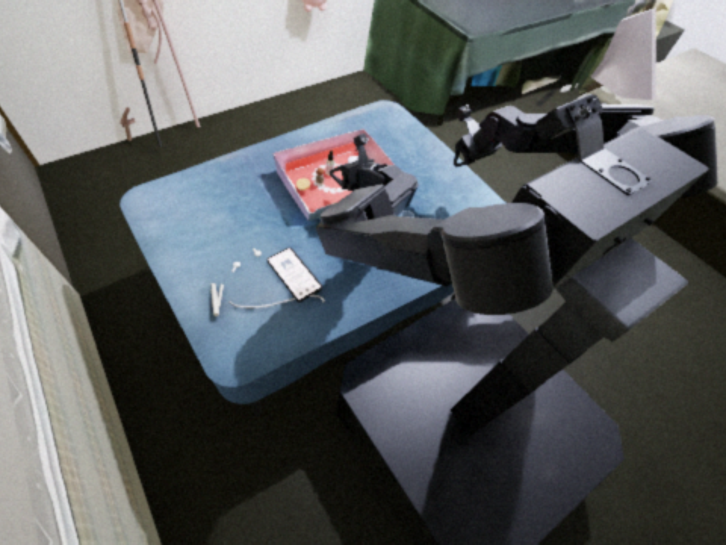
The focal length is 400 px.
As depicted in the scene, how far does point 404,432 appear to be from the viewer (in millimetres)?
1072

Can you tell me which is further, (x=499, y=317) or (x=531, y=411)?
(x=499, y=317)

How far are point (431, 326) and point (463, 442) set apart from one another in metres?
0.343

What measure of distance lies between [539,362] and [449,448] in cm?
44.4

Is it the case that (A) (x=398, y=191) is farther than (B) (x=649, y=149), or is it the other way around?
(A) (x=398, y=191)

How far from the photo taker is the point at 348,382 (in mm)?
1130

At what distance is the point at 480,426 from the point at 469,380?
0.175m

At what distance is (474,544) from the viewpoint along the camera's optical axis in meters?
0.948

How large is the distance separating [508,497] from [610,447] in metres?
0.329

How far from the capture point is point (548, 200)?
0.519m

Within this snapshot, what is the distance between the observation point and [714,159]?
64.7 cm

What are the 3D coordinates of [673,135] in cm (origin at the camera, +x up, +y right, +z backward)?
(20.3, 46.0, -62.8)

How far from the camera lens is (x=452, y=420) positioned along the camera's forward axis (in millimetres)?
1106

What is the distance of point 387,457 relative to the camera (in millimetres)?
1030

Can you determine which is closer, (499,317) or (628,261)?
(628,261)

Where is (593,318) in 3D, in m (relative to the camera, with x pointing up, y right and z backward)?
(-0.066, 0.330, -0.599)

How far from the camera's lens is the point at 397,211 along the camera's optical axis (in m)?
0.944
